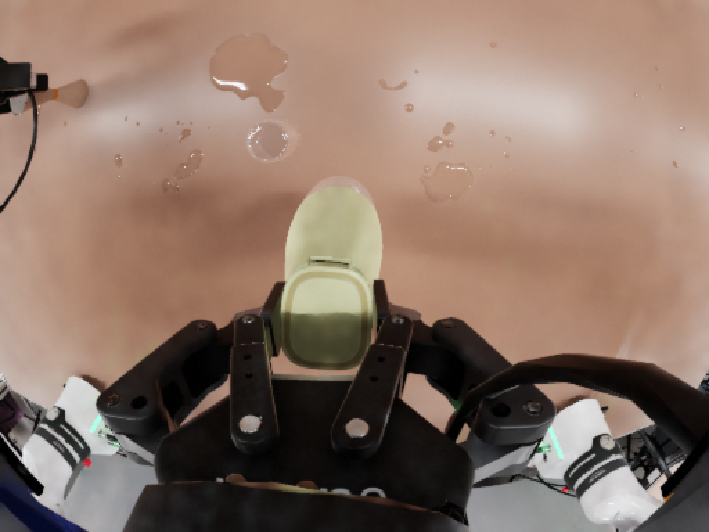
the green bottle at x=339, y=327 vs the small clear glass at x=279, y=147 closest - the green bottle
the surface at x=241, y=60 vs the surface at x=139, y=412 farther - the surface at x=241, y=60
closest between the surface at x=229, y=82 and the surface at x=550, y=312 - the surface at x=229, y=82
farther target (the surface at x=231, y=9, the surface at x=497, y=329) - the surface at x=497, y=329
